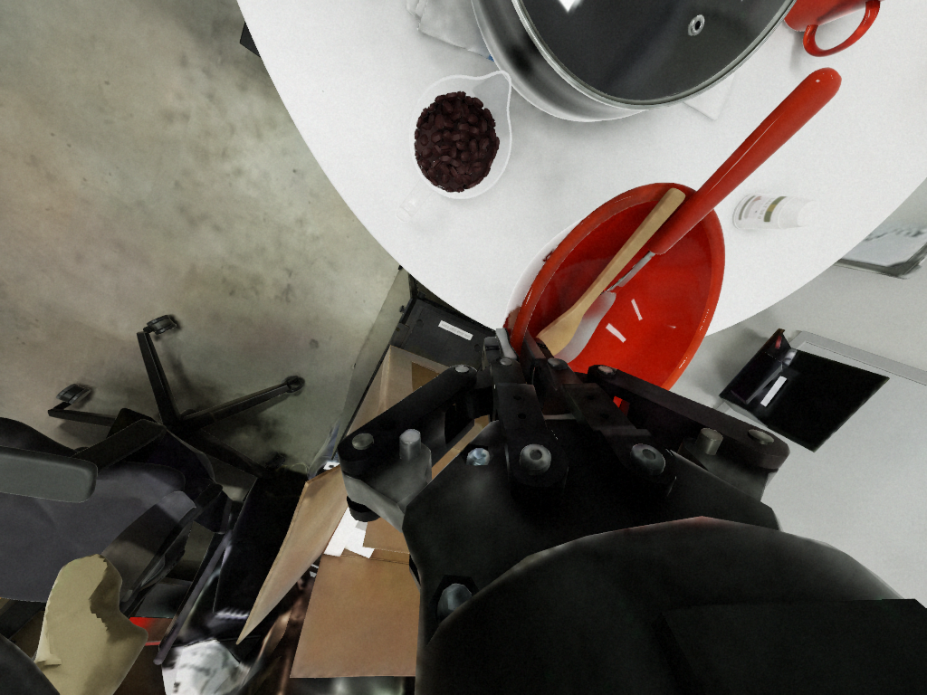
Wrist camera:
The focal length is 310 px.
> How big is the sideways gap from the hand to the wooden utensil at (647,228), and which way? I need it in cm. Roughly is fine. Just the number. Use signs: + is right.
7
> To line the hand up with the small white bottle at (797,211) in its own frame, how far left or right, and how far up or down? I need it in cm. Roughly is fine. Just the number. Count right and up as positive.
35, 6
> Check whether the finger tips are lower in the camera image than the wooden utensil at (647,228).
yes
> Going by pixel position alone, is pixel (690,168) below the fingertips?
no
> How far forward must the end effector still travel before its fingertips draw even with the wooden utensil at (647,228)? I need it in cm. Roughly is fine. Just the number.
1
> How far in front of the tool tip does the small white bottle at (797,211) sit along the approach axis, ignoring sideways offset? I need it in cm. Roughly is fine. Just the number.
21
